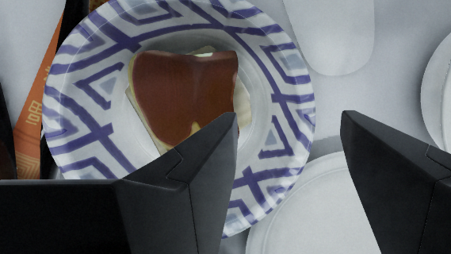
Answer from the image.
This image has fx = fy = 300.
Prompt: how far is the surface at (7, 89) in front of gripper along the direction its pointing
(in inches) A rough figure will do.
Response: 3 inches

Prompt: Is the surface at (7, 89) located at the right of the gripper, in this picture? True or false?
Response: false

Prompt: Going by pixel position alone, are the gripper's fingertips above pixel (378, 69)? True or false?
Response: false

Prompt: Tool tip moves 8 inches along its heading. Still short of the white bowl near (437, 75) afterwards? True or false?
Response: false

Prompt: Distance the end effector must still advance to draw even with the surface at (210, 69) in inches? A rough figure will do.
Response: 3 inches

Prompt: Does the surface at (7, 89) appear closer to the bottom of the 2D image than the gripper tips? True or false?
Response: false

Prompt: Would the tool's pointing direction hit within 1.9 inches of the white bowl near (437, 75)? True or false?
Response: false

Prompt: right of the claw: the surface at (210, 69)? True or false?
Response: false

